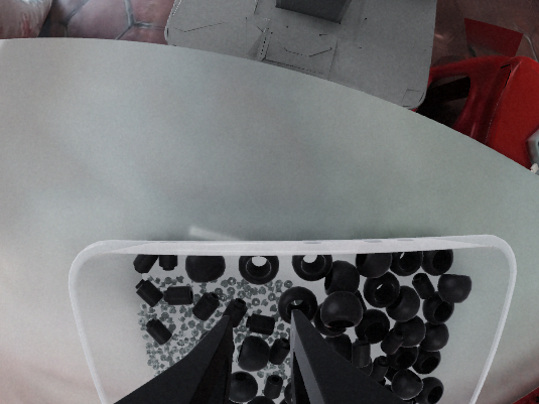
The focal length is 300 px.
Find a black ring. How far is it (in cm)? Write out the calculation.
Pixel: (248, 274)
Edge pixels: (238, 270), (278, 270)
Apparent span = 278 − 238 = 40 px
Actual span ≈ 1.7 cm
Distance = focal length × actual span ÷ apparent span = 300 × 1.7 ÷ 40 = 12.8 cm
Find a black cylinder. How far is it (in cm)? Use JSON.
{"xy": [265, 323], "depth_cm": 13.0}
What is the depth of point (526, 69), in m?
0.313
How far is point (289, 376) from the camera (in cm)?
14.5
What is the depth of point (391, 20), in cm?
45.1
